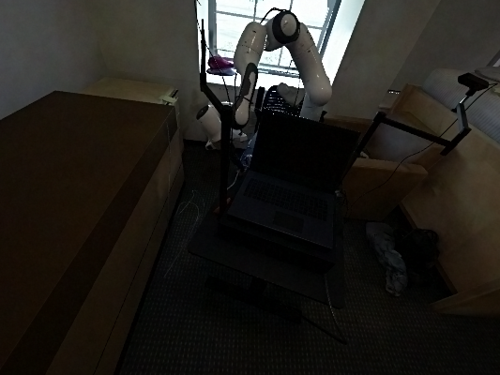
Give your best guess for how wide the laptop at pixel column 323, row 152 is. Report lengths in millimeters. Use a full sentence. In reality, the laptop at pixel column 323, row 152 is 385 millimeters wide.
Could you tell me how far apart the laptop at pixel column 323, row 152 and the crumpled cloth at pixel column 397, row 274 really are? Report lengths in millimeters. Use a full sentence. The real-world distance between the laptop at pixel column 323, row 152 and the crumpled cloth at pixel column 397, row 274 is approximately 1269 millimeters.
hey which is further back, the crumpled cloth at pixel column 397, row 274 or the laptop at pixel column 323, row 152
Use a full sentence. Of the crumpled cloth at pixel column 397, row 274 and the laptop at pixel column 323, row 152, the camera is farther from the crumpled cloth.
